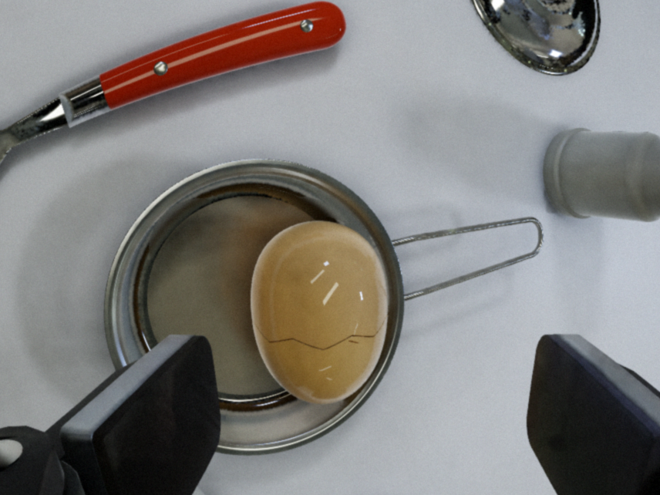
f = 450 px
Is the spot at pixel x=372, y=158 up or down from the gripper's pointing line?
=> up
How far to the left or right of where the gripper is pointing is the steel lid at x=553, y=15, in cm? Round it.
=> 9 cm to the right
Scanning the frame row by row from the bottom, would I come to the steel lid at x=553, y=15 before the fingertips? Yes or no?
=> no
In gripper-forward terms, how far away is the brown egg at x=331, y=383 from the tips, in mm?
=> 49 mm
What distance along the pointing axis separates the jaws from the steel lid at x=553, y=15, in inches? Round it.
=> 5 in
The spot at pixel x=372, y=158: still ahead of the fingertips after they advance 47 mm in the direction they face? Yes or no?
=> yes
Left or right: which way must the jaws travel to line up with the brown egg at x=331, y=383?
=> left
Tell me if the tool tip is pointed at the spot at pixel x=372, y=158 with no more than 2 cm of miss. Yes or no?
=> no
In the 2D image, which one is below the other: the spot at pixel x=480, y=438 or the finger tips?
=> the spot at pixel x=480, y=438
